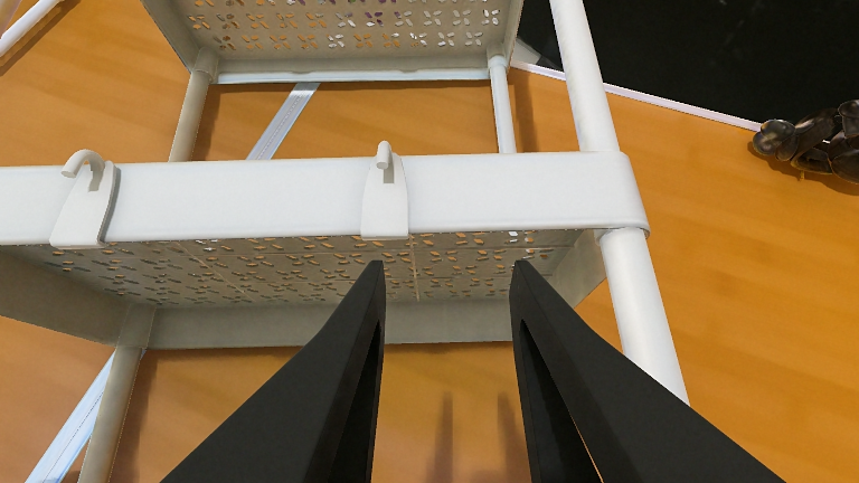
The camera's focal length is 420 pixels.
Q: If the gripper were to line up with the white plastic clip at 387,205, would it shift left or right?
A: Left
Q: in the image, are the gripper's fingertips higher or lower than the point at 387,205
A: Lower
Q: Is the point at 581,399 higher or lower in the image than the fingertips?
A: Lower
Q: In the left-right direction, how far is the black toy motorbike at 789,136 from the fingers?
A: Right: 31.2 cm
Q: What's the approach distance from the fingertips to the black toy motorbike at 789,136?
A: 25.9 cm
